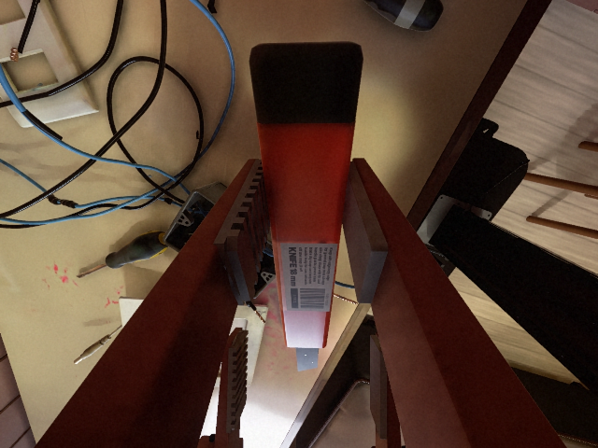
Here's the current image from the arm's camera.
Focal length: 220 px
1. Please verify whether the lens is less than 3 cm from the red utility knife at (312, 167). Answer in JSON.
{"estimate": false}
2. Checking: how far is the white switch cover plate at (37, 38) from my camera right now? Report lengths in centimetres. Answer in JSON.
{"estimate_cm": 17.8}
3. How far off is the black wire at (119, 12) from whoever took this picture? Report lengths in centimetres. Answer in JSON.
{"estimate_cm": 17.2}
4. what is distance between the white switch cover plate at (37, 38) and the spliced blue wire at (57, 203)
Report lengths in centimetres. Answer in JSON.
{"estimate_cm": 13.4}
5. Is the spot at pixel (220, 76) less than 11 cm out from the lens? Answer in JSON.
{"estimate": false}
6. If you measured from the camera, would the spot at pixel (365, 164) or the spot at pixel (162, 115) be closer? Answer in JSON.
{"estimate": "spot at pixel (365, 164)"}
